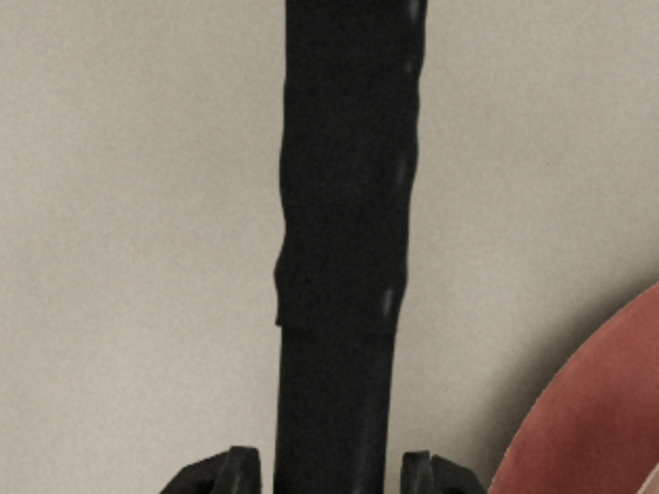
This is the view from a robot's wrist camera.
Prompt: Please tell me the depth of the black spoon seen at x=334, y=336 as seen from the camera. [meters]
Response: 0.118

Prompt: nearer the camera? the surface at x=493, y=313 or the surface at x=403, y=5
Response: surface at x=403, y=5

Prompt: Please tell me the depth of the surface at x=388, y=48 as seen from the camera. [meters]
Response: 0.135

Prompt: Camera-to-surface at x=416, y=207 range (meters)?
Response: 0.226

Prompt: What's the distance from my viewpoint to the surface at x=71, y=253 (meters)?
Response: 0.229

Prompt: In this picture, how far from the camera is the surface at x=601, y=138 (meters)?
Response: 0.226

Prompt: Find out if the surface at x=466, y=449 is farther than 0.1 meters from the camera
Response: Yep.

